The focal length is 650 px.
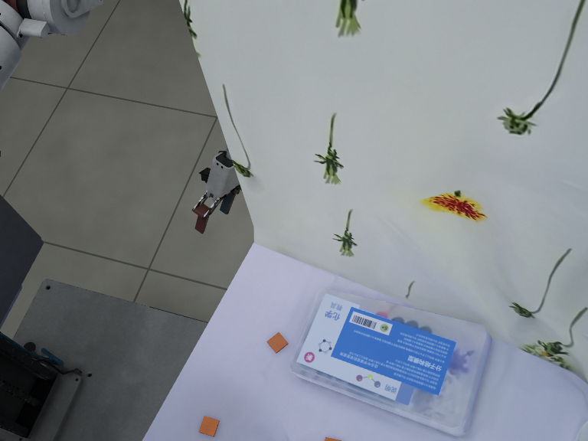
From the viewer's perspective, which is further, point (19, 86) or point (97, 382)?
point (19, 86)

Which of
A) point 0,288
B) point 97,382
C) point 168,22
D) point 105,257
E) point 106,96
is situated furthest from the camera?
point 168,22

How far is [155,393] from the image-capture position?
140.4cm

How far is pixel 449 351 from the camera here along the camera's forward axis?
0.990 m

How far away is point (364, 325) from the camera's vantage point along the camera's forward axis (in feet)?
3.360

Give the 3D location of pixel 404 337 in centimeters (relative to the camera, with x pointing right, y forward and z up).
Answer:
(17.1, 100.8, -18.1)

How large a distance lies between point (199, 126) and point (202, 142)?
7.1cm

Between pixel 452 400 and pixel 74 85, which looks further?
pixel 74 85

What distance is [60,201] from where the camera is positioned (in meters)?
2.165

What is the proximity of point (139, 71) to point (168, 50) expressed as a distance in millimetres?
139

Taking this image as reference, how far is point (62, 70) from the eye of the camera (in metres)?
2.457

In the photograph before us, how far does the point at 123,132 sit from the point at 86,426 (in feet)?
3.859

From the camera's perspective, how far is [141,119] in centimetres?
230.0

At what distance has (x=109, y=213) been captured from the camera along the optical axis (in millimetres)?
2121

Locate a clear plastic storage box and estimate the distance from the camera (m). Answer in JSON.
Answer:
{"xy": [423, 381], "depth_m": 0.972}

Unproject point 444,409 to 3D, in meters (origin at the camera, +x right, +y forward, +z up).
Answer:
(0.219, 0.949, -0.276)

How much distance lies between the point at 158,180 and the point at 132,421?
0.971 meters

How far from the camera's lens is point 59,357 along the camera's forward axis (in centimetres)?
146.7
